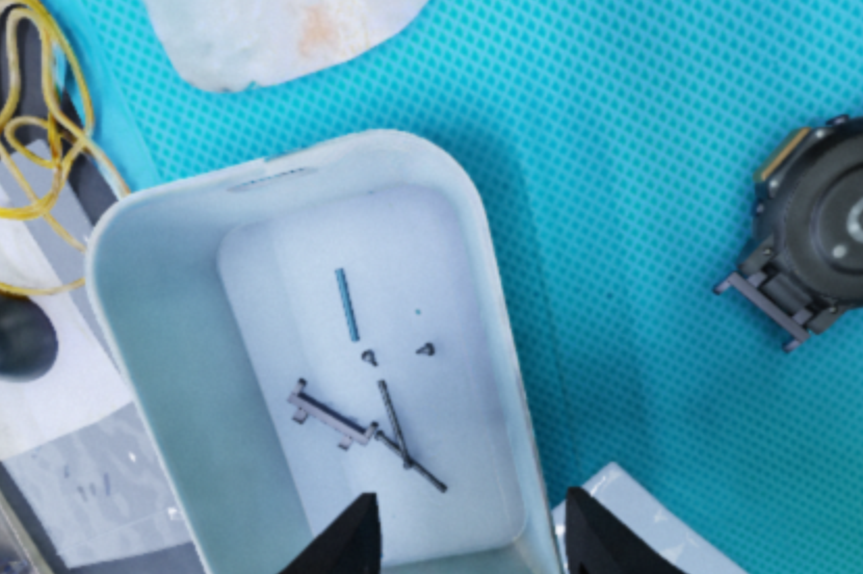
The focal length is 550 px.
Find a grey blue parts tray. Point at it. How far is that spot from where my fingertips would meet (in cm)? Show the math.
Where the fingertips would meet: at (472, 513), depth ≈ 11.4 cm
Grey blue parts tray: at (225, 277), depth ≈ 15.6 cm
Forward = object depth - fingertip depth = 15.6 - 11.4 = 4.2 cm
Right of the fingertips ≈ -7.0 cm
Down from the fingertips ≈ -5.5 cm
Straight-line distance = sqrt(forward^2 + right^2 + down^2) = sqrt(4.2^2 + (-7.0)^2 + (-5.5)^2) = 9.8 cm
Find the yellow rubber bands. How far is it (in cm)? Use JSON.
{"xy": [48, 28], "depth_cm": 13.9}
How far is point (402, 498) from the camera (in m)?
0.174
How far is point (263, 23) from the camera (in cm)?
13.6
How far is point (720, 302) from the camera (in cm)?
15.3
